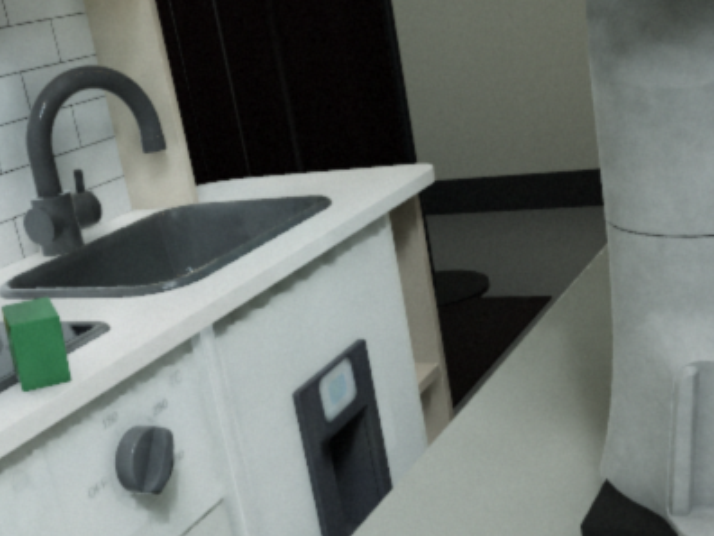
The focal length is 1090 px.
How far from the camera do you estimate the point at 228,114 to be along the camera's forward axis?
7.175ft

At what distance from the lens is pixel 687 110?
1.538 ft

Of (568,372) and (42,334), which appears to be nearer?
(42,334)

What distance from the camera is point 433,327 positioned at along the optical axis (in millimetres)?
1018

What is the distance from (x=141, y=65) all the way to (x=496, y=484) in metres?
0.529

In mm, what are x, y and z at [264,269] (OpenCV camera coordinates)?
(-62, 1, 731)

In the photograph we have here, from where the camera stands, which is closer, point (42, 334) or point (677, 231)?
point (677, 231)

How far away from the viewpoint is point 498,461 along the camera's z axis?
0.659 meters

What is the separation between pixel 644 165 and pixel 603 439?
23.1 centimetres

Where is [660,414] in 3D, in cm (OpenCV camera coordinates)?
(14.1, 6.8, 50.7)

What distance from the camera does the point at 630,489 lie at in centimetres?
54.0

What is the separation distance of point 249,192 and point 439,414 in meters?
0.278

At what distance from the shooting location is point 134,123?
3.257 ft

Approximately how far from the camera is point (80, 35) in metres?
0.971

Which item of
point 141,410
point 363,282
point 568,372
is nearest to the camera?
point 141,410

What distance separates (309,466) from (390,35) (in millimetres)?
1651

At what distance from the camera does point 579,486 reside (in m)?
0.612
